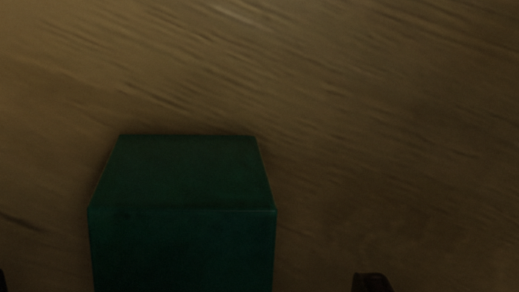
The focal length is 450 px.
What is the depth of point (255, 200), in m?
0.120
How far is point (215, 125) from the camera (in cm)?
16.3
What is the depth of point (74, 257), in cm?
18.2
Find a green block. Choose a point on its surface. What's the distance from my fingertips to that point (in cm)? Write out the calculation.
Where the fingertips would meet: pixel (184, 262), depth ≈ 12.5 cm
Green block: pixel (191, 240), depth ≈ 11.9 cm
Forward = object depth − fingertip depth = 11.9 − 12.5 = -0.6 cm
Right of the fingertips ≈ 0.2 cm
Down from the fingertips ≈ -0.8 cm
Total distance = √(forward² + right² + down²) = √((-0.6)² + 0.2² + (-0.8)²) = 1.0 cm
